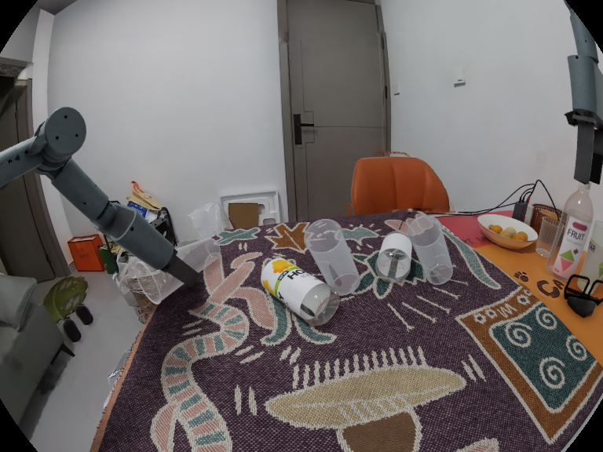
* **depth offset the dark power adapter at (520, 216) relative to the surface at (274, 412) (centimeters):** 33.3
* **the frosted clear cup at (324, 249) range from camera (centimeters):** 39.4
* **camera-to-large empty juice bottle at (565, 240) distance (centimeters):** 28.1
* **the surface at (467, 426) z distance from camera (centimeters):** 13.7
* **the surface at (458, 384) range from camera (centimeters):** 18.8
